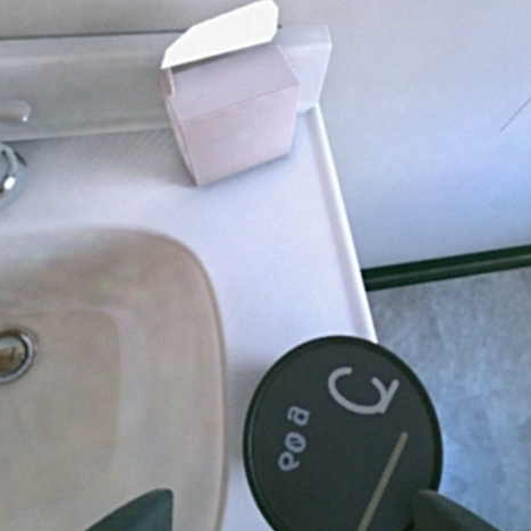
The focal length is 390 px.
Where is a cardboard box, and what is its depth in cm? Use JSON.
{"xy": [227, 140], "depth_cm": 27.2}
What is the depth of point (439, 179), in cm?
60.2
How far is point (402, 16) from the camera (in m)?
0.306
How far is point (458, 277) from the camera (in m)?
1.161
